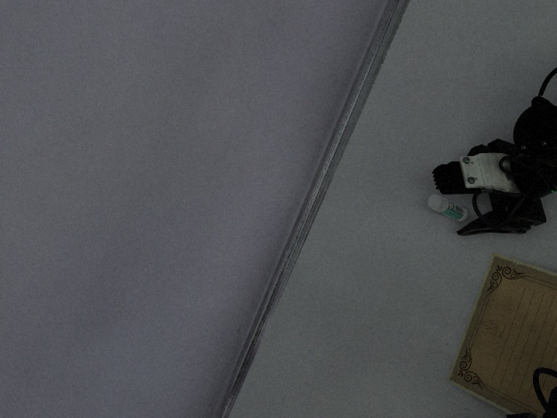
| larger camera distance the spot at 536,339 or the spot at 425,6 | the spot at 425,6 |
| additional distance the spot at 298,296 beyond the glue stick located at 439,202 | 217 mm |
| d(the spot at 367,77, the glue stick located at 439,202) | 333 mm |
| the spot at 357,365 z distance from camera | 918 mm |
